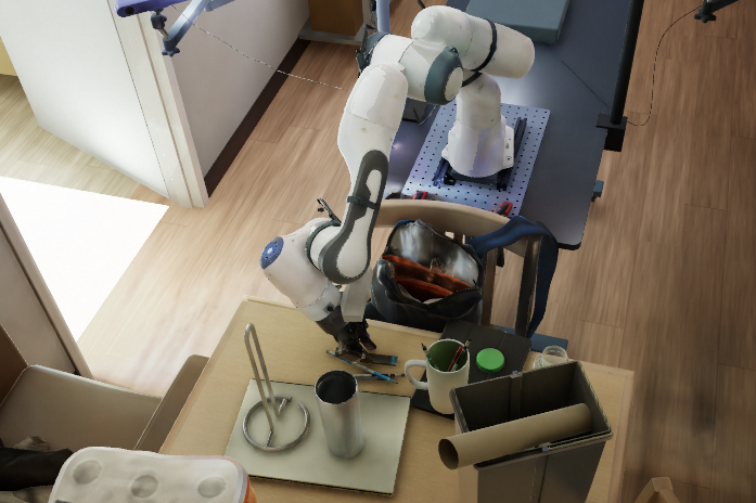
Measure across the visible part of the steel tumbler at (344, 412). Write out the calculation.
Physical size ≈ 7.5 cm
Edge pixels: (320, 416), (360, 411)
Apparent size = √((360 - 320)² + (416 - 411)²) = 40 px
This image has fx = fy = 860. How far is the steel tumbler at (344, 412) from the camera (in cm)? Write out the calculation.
Depth = focal length × physical size / apparent size = 860 × 7.5 / 40 = 161.2 cm
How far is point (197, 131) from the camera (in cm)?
325.1
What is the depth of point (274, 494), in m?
1.669
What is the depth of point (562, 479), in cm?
139.3
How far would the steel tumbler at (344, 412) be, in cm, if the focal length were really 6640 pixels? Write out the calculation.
Depth = focal length × physical size / apparent size = 6640 × 7.5 / 40 = 1245.0 cm
